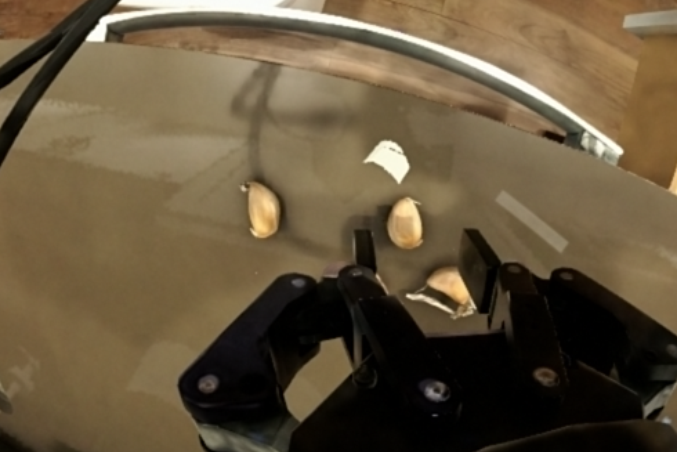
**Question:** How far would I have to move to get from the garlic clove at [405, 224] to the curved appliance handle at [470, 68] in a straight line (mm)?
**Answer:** 162 mm

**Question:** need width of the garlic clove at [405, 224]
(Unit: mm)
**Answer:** 19 mm

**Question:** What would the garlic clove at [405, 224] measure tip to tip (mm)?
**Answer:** 28 mm

